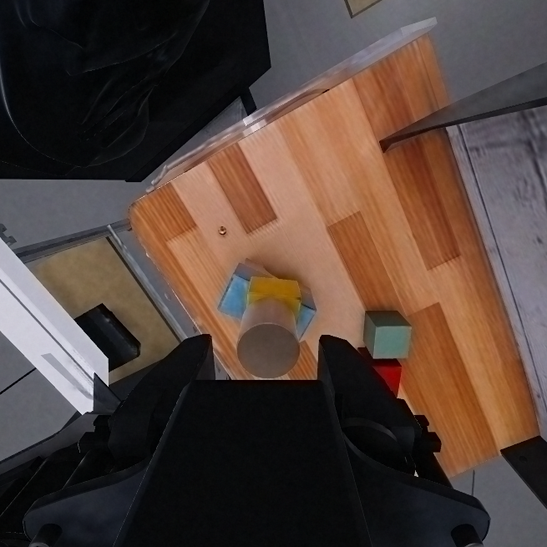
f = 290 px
I want to know how far the green cube near [385, 331] is from the camera.
A: 32.6 centimetres
B: 22.7 centimetres
-> B: 22.7 centimetres
Please compare the yellow cube near [256, 285] and the natural wood cylinder near [276, 332] and say which is nearer to the camera.
A: the natural wood cylinder
B: the yellow cube
-> A: the natural wood cylinder
Please report the distance between the lens and the point at [344, 390].
A: 1.4 centimetres
B: 8.8 centimetres
C: 2.6 centimetres
D: 4.8 centimetres
-> B: 8.8 centimetres
So how far away from us is the point at [60, 441] in this picture?
A: 59.0 centimetres
B: 126.7 centimetres
C: 27.5 centimetres
-> C: 27.5 centimetres
